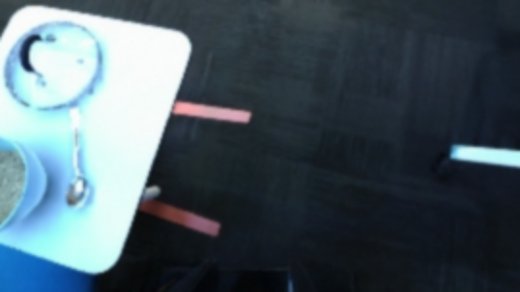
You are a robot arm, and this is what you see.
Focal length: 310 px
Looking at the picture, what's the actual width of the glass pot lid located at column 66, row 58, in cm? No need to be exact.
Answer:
My estimate is 17 cm.
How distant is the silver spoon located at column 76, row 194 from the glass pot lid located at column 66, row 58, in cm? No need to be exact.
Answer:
Somewhere around 23 cm.
